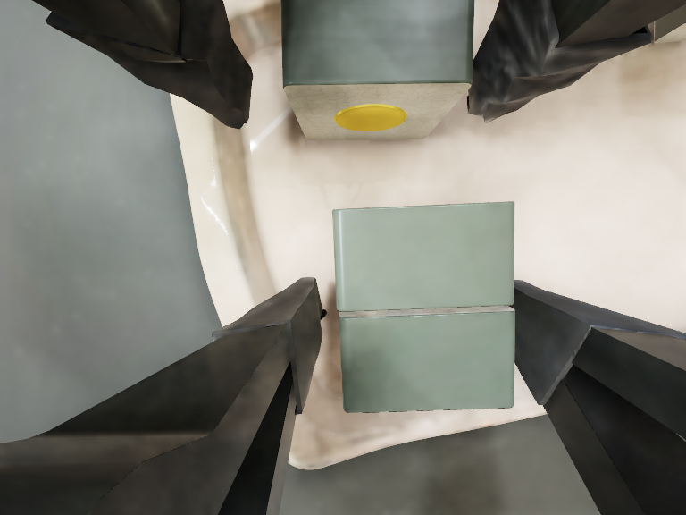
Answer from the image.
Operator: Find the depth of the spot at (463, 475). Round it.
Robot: About 4 inches from the camera.
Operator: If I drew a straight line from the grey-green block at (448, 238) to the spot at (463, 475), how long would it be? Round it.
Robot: roughly 4 inches
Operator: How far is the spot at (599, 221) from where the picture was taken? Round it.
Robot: It's 4 inches away.
